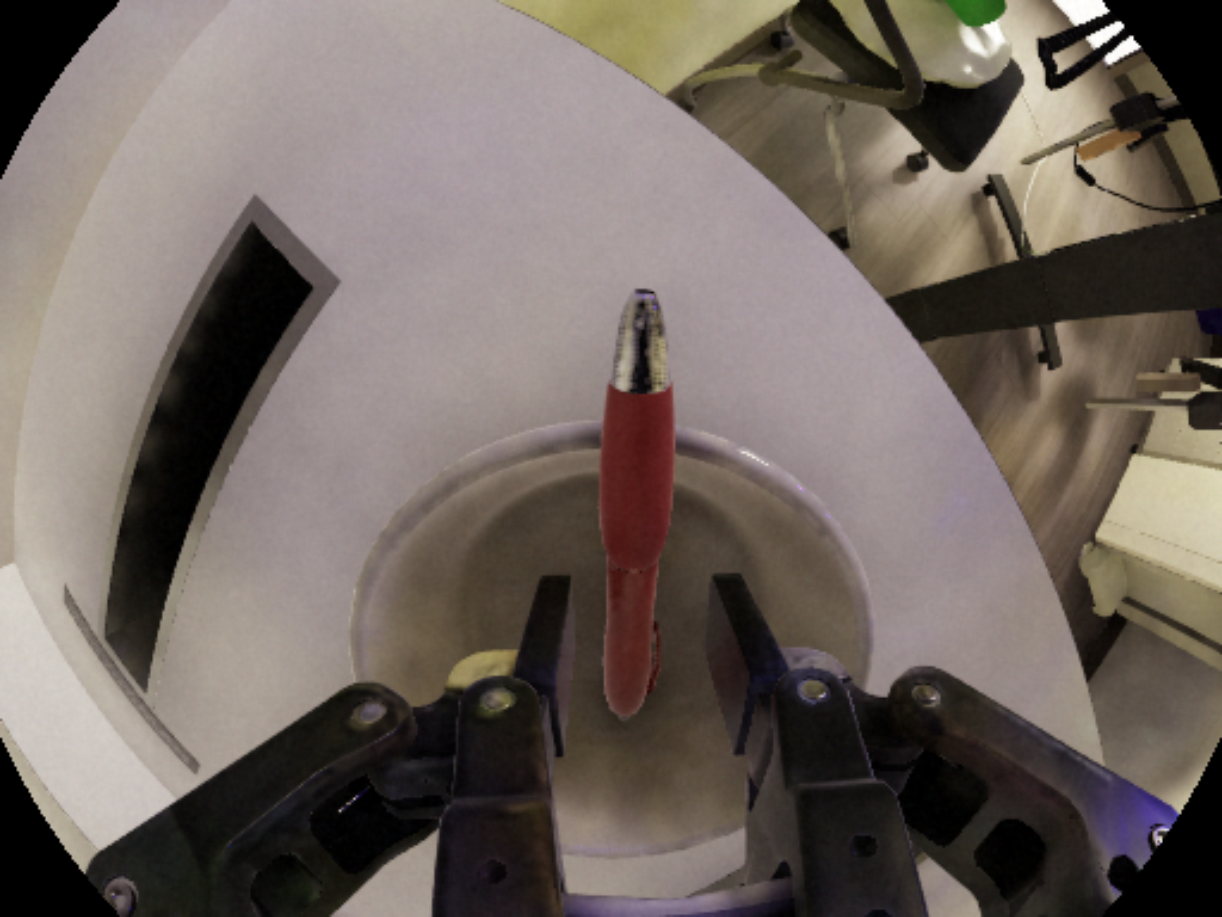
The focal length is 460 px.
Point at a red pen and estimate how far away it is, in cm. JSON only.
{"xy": [628, 672], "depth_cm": 11.1}
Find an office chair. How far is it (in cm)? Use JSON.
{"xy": [924, 115], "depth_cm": 44.0}
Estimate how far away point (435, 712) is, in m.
0.060
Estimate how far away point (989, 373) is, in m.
0.990
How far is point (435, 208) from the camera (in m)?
0.135
